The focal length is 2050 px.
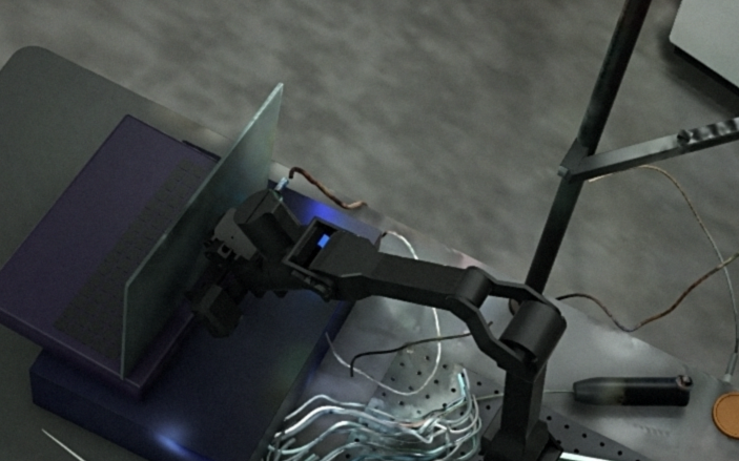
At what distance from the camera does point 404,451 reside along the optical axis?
258.9 cm

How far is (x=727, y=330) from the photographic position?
3752 millimetres

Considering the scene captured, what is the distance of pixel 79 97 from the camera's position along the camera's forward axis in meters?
2.883

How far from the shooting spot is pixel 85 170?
2658mm

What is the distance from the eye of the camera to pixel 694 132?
2446 millimetres

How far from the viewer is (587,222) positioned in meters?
3.858

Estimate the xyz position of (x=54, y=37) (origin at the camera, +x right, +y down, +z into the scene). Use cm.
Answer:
(-61.9, -38.0, 401.0)

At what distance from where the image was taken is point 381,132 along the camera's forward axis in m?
3.938

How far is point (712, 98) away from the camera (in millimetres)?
4031

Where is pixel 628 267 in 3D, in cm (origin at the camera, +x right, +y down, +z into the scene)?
(48.1, 6.8, 381.1)

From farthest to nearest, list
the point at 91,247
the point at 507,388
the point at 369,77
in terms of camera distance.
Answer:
1. the point at 369,77
2. the point at 91,247
3. the point at 507,388

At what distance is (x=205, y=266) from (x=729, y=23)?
1578mm

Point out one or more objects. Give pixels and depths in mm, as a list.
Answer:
- laptop (142, 196): 2644 mm
- dark cylinder (595, 396): 2661 mm

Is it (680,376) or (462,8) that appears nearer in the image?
(680,376)

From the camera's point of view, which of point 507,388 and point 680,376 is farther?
point 680,376

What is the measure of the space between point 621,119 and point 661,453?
4.680ft

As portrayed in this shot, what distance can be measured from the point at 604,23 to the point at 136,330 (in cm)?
191.9

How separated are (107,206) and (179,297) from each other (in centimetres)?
17.7
